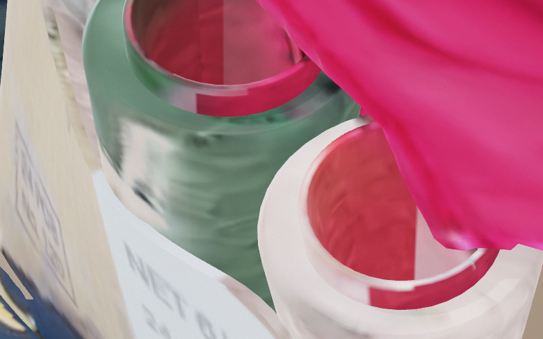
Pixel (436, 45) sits 22.7in from the camera.
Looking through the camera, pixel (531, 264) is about 22.0in away.
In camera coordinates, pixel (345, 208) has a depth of 22.9in.
